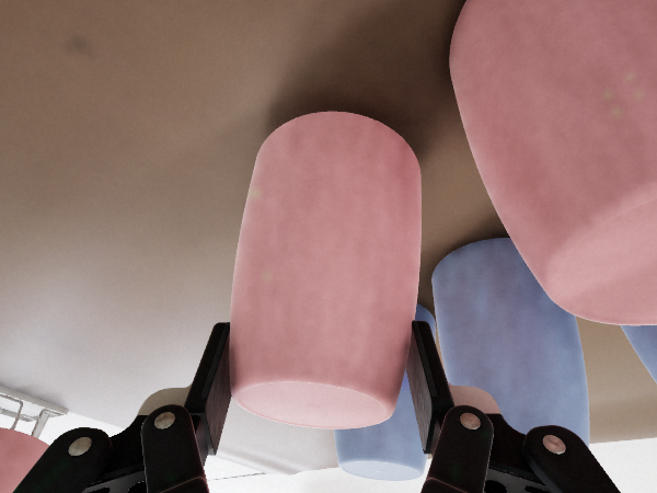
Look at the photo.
Between the point at x=461, y=215 and the pink cup at pixel x=345, y=239, the distance is 4.7 inches.
The point at x=143, y=339 lies at a distance from the white cup rack at pixel x=44, y=419 of about 15.7 inches.
Measured point to point, the point at x=165, y=99 and the point at x=94, y=314 are 10.0 inches apart.
The image puts the white cup rack at pixel x=44, y=419 at a depth of 25.0 inches.
From the look of it, the pink cup at pixel x=345, y=239 is 5.1 inches from the camera.
Going straight from the point at x=21, y=68 to the point at x=3, y=312 covers 11.4 inches.
The point at x=3, y=312 lies at roughly 15.0 inches from the camera.
